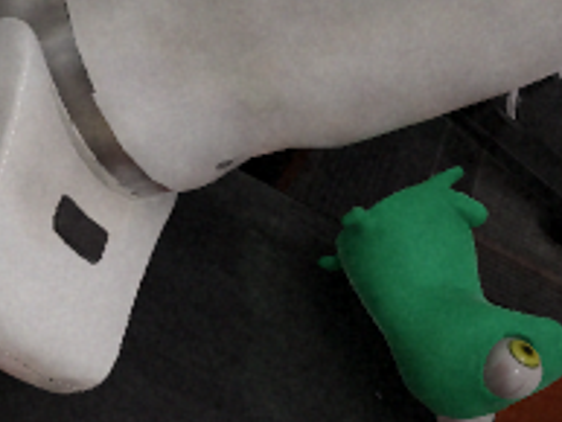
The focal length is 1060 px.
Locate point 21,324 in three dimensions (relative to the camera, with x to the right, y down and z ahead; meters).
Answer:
(-0.059, 0.026, 0.235)

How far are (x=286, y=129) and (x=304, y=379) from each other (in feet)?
0.937

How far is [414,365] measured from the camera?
0.502 meters

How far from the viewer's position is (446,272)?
522 mm

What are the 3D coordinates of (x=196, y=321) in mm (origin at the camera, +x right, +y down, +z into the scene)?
(-41, 54, 513)

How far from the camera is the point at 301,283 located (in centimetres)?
55.2

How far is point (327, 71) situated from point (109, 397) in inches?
10.93

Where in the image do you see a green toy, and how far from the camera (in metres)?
(505,353), 0.489 metres

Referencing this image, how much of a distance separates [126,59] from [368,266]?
0.301 meters

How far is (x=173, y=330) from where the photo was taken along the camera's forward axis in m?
0.505

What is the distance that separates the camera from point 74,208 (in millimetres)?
249

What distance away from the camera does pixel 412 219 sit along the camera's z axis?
0.529 m

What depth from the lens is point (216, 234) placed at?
0.550 meters

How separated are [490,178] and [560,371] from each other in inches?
50.94

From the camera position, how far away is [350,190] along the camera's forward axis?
166.3cm
